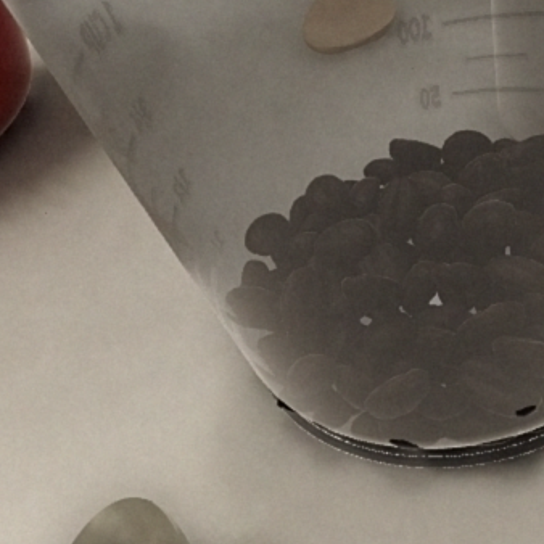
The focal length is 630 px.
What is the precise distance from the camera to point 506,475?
8.2cm

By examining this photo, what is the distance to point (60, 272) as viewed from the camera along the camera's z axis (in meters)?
0.160

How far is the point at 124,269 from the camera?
15.2 cm

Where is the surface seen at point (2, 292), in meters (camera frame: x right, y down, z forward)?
(-0.067, 0.007, 0.162)

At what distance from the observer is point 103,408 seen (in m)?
0.118

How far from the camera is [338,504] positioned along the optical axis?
87 mm

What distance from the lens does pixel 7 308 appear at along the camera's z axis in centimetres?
15.6

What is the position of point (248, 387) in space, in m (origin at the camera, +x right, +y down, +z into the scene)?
(-0.004, 0.021, 0.110)

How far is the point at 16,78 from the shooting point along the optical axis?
238 mm

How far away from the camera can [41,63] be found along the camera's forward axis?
0.295 m

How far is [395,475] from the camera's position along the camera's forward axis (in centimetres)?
8.7

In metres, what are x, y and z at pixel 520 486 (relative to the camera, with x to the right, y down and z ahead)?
(0.033, 0.029, 0.080)
